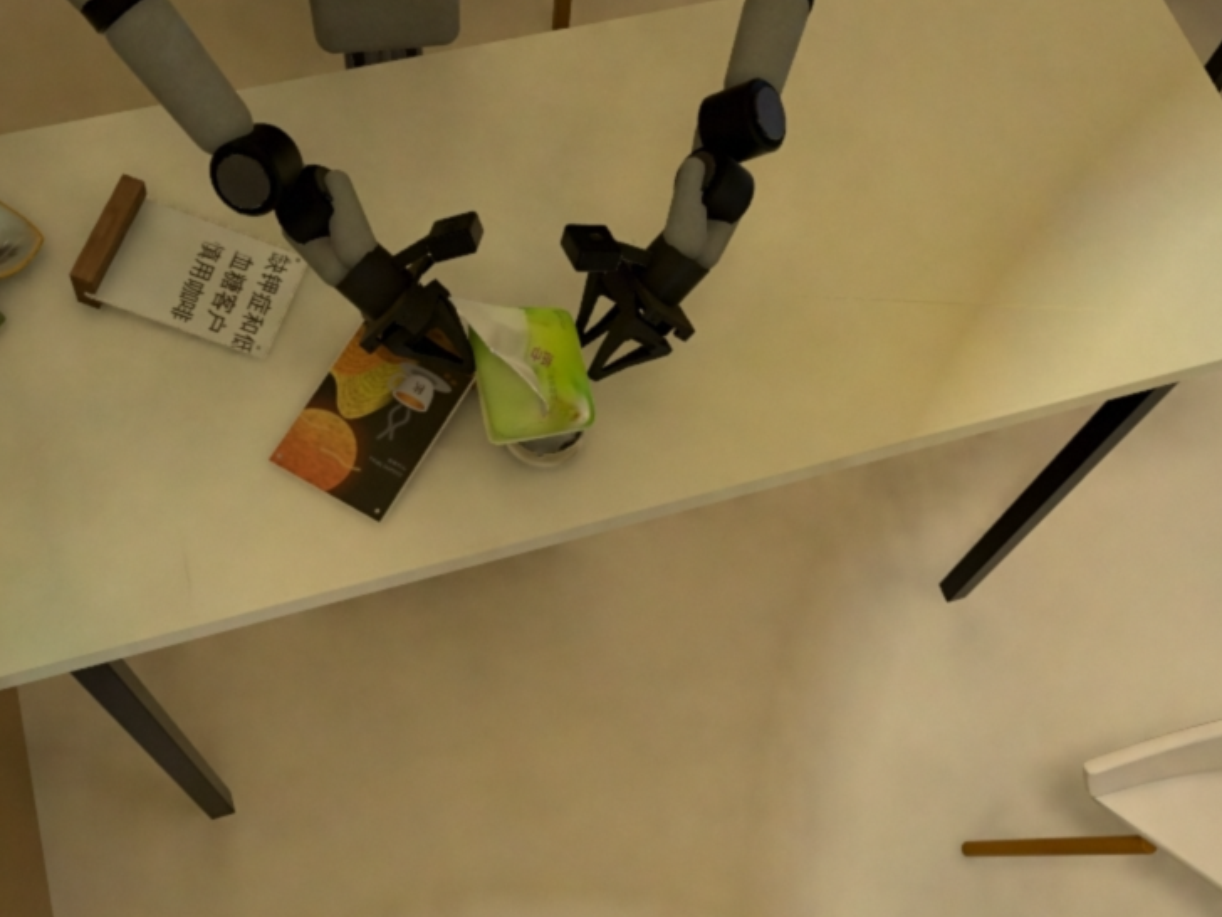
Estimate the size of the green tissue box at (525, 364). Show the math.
Actual span ≈ 12.2 cm
Edge pixels: (511, 307), (543, 438)
Apparent span = √((543 - 511)² + (438 - 307)²) = 135 px
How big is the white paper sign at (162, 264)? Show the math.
Actual span ≈ 19.8 cm
Edge pixels: (90, 232), (281, 319)
Apparent span = √((281 - 90)² + (319 - 232)²) = 210 px
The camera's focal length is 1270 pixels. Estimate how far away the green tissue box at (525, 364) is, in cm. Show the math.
Distance = focal length · actual span / apparent span = 1270 · 12.2 / 135 = 114.8 cm
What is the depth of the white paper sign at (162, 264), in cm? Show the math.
Distance = focal length · actual span / apparent span = 1270 · 19.8 / 210 = 119.7 cm
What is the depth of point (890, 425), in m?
1.31
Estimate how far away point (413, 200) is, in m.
1.36
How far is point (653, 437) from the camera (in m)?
1.28
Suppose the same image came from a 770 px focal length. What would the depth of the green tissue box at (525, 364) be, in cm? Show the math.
Distance = focal length · actual span / apparent span = 770 · 12.2 / 135 = 69.6 cm
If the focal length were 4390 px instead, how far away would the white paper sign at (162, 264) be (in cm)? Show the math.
Distance = focal length · actual span / apparent span = 4390 · 19.8 / 210 = 413.9 cm
